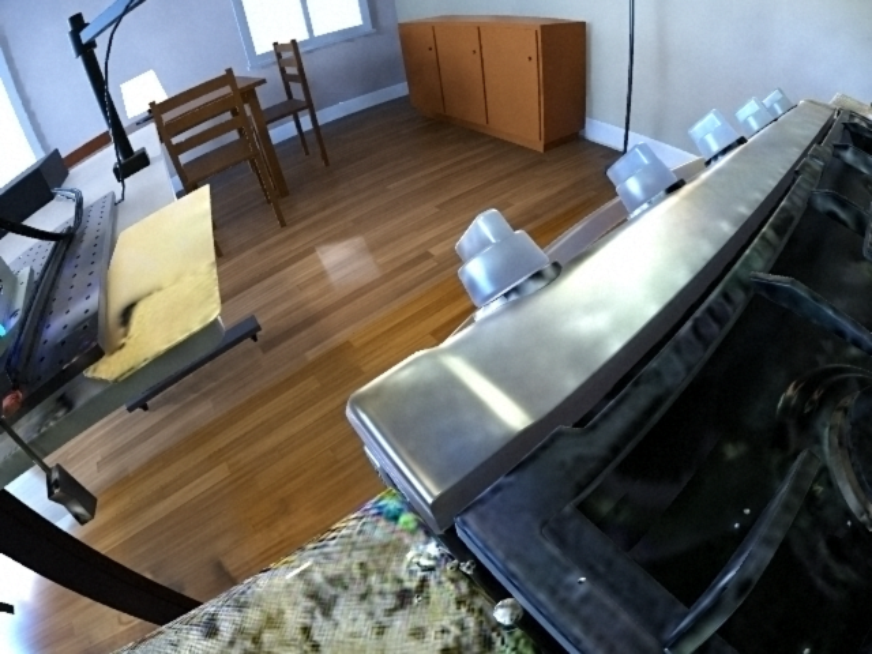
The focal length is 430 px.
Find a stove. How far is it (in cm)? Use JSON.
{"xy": [547, 549], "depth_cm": 9.5}
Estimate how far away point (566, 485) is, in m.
0.106
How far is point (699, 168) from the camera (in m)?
0.455
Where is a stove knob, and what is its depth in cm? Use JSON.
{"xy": [487, 239], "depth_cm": 18.7}
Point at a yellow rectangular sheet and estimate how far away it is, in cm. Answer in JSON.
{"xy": [149, 299], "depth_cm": 28.6}
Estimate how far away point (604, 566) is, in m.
0.091
